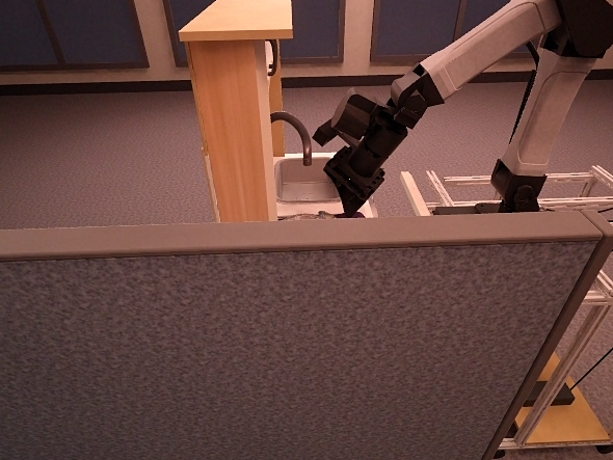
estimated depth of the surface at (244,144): 47.8 cm
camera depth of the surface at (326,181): 115.3 cm
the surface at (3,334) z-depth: 43.8 cm
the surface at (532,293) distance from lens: 43.0 cm
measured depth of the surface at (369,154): 68.5 cm
